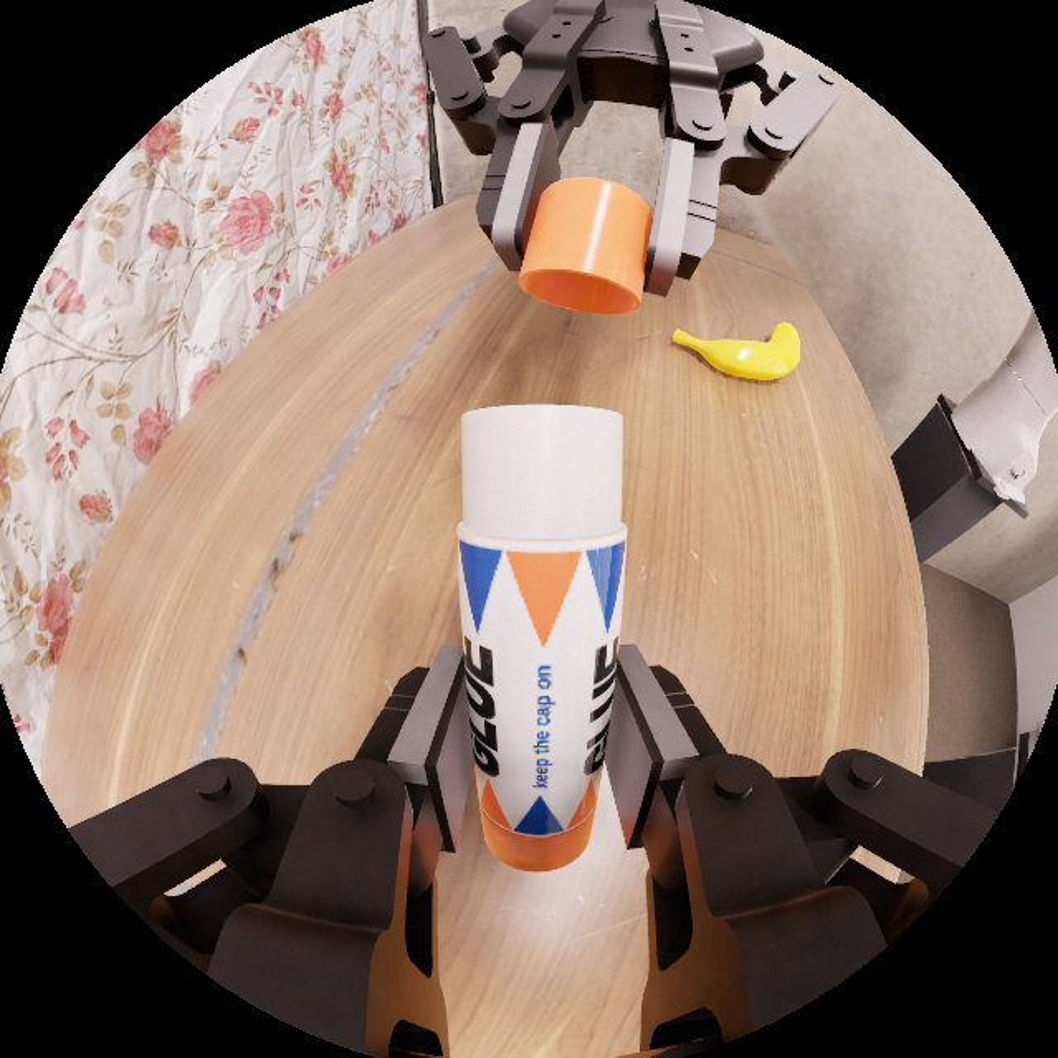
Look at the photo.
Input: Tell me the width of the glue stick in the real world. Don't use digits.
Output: Twenty-four millimetres.
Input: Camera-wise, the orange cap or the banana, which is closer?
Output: The orange cap.
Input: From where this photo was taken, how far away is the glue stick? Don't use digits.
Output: Forty-seven millimetres.
